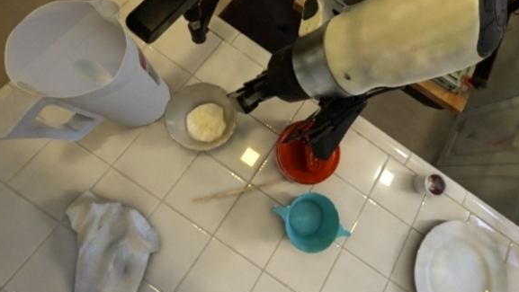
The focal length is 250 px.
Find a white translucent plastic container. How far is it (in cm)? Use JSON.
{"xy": [106, 44], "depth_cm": 40.5}
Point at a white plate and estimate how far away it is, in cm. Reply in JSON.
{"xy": [457, 253], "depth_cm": 52.4}
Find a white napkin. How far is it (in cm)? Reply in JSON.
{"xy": [117, 229], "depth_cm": 41.3}
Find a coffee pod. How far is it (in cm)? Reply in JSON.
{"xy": [428, 182], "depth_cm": 51.1}
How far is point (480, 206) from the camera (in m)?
0.57
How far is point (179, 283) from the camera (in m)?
0.43
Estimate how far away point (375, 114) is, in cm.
161.6
